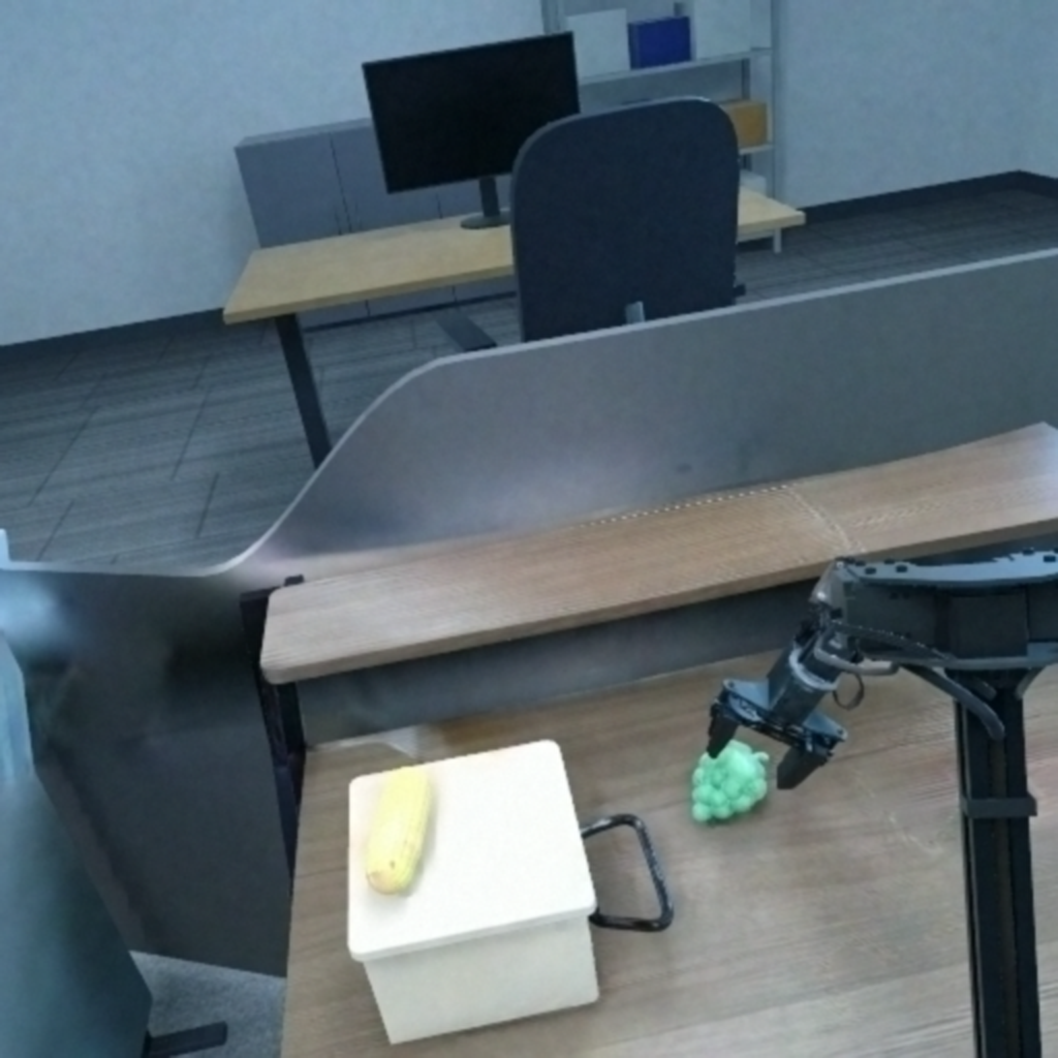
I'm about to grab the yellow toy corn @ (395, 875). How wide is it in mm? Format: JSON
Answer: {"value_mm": 32}
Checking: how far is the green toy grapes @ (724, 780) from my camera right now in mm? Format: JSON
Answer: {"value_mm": 735}
